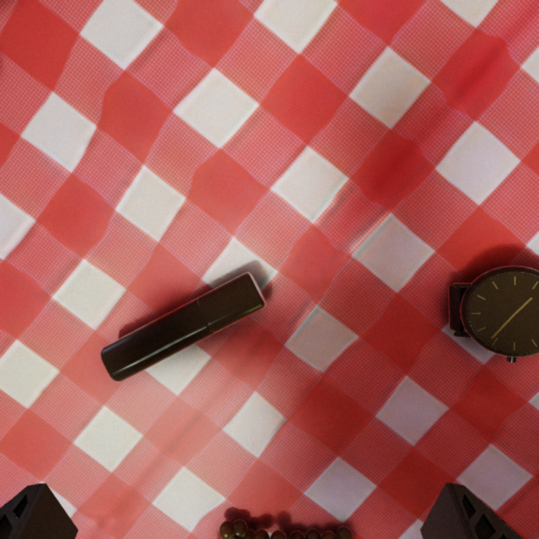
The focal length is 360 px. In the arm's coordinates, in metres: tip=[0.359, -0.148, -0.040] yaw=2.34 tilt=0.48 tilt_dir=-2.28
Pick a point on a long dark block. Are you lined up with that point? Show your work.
Long dark block: at (216, 303)
Where the gripper would land: (263, 364)
Error right in the picture ~ -0.018 m
Error up in the picture ~ 0.033 m
Picture right, in the arm's axes = (cos(yaw), sin(yaw)) = (cos(2.34), sin(2.34)) = (-0.696, 0.718)
Picture up, in the arm's axes = (-sin(yaw), cos(yaw)) = (-0.718, -0.696)
Move = error right * picture right + error up * picture up = -0.018 * (-0.696, 0.718) + 0.033 * (-0.718, -0.696) = (-0.011, -0.036) m
Target = tip + move = (0.359, -0.148) + (-0.011, -0.036) = (0.348, -0.184) m
Length of the move = sqrt((-0.011)**2 + (-0.036)**2) = 0.038 m
Lined up (within 0.02 m)? 0.038 >= 0.02, so no
